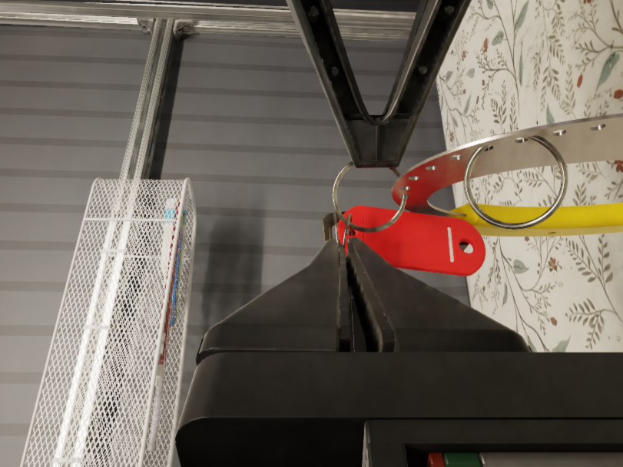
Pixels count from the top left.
(1) Relative distance to fingertips: is the point at (573, 274) or the point at (424, 58) closer?
Solution: the point at (424, 58)
(2) how much left or right till im lined up with the point at (622, 219)
[centimetres] No need to be exact.
Solution: 10 centimeters to the right
(3) From where this photo was taken, how far away is the point at (622, 219)? [centimetres] No need to be exact.
Solution: 17 centimeters
